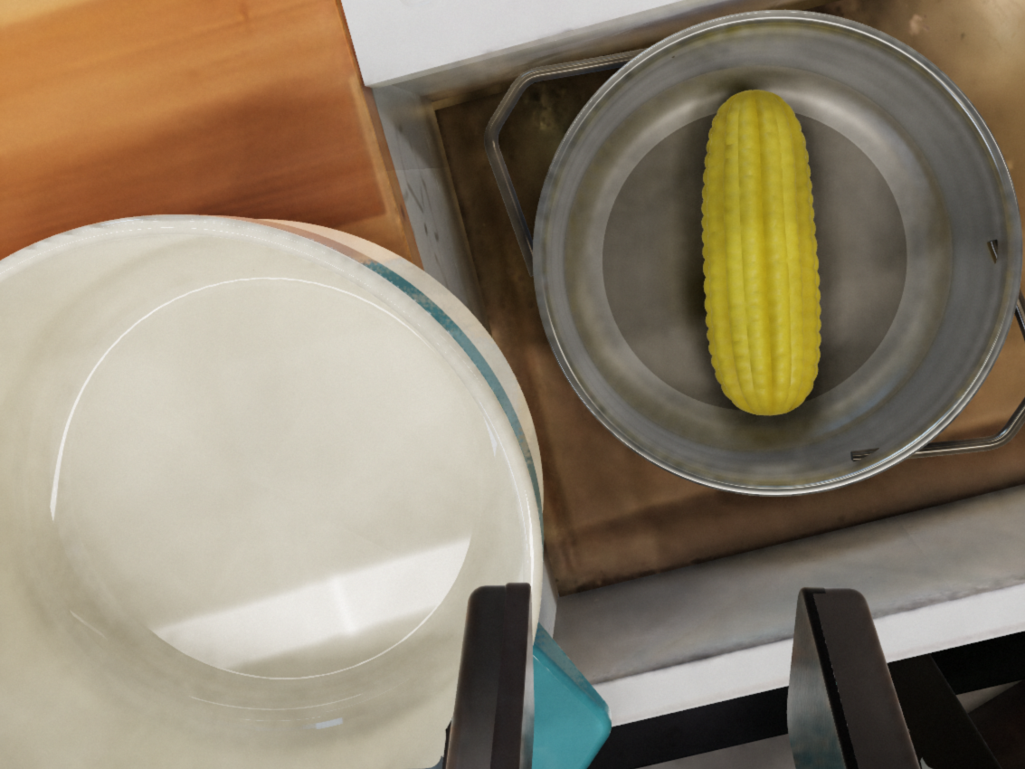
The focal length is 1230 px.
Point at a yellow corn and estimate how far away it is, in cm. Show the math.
Pixel: (756, 137)
Edges: (751, 89), (768, 415)
Size in pixels = sqrt((768 - 751)^2 + (415 - 89)^2) = 326 px
Real size: about 9.0 cm
Distance from the camera = focal length * real size / size in pixels = 1230 * 9.0 / 326 = 34.0 cm
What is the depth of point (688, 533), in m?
0.36
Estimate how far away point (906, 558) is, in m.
0.33
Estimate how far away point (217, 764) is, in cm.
26.4
